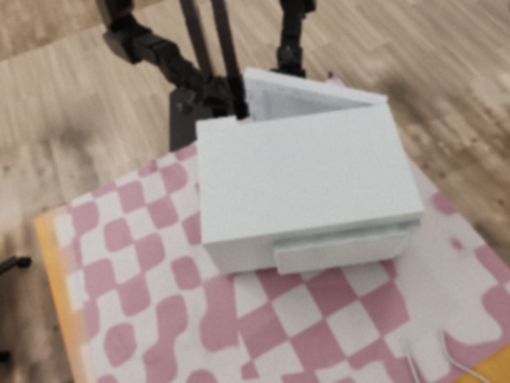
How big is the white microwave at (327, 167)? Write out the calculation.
Physical size ≈ 44.8 cm
Edge pixels: (198, 174), (409, 164)
Size in pixels = √((409 − 198)² + (174 − 164)²) = 211 px
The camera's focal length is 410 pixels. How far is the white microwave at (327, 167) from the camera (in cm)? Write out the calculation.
Distance from the camera = focal length × physical size / size in pixels = 410 × 44.8 / 211 = 87.1 cm
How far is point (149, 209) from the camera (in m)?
1.123
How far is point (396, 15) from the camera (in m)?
2.521
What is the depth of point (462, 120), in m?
2.104
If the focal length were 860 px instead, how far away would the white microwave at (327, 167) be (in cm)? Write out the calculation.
Distance from the camera = focal length × physical size / size in pixels = 860 × 44.8 / 211 = 182.6 cm
